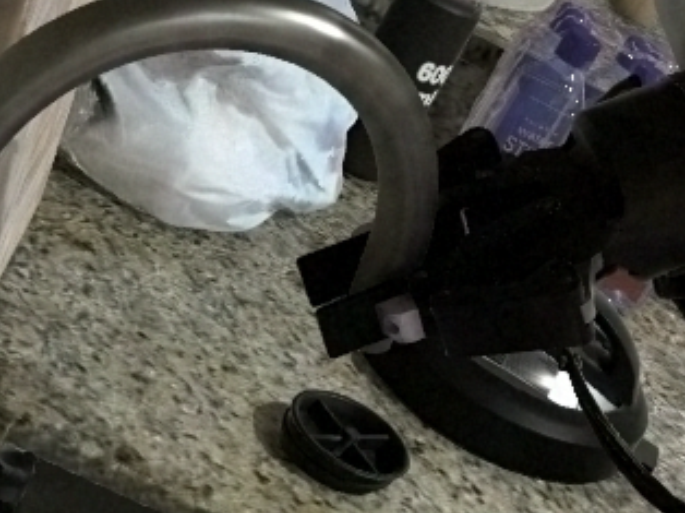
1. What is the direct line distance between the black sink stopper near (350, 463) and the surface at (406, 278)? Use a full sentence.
The actual distance between the black sink stopper near (350, 463) and the surface at (406, 278) is close to 16.1 inches.
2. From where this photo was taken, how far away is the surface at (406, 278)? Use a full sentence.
From the viewpoint of this photo, the surface at (406, 278) is 29.3 inches away.
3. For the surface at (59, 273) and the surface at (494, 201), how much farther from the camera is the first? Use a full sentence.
In this image, the surface at (59, 273) is behind the surface at (494, 201) by roughly 16.1 inches.
